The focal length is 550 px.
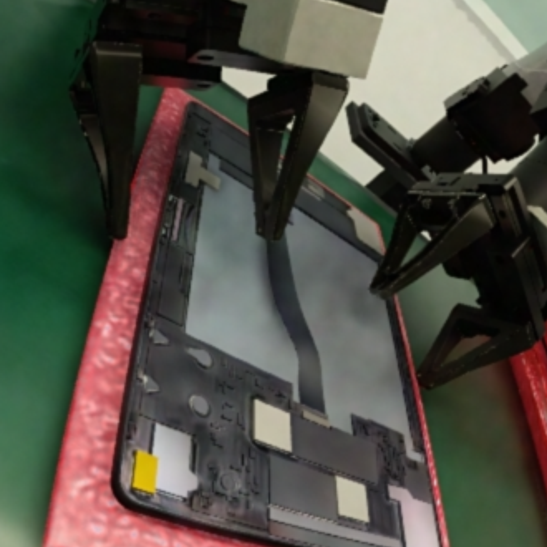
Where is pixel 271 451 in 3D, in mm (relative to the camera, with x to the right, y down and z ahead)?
(-1, 66, 196)

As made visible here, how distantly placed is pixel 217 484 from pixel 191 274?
0.09 m

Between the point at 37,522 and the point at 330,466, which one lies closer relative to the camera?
the point at 37,522

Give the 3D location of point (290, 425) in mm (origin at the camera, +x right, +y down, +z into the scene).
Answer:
(7, 60, 211)

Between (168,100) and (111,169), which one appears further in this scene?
(168,100)

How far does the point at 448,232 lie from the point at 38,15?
10.67 inches

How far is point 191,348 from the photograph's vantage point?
0.20m

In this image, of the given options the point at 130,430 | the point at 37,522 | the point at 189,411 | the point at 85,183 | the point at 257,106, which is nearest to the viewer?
the point at 37,522

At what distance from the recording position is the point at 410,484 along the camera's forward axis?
24.0cm

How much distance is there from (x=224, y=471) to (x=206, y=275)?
0.09 m

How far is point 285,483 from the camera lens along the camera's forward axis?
0.623 feet

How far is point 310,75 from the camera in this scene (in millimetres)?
219

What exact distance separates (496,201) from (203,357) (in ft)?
0.63

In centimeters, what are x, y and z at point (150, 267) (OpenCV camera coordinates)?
(-4.9, -0.3, 21.5)

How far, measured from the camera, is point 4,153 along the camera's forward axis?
0.693 ft

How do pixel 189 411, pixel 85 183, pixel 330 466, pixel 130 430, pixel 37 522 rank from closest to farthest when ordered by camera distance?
pixel 37 522, pixel 130 430, pixel 189 411, pixel 330 466, pixel 85 183

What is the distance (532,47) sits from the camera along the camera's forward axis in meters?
1.20

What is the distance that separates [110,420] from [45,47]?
222mm

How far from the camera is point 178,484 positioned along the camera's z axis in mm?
160

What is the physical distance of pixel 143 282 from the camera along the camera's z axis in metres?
0.21

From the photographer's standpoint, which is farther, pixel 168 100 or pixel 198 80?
pixel 168 100

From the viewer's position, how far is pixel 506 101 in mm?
498

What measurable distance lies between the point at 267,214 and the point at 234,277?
3.2cm
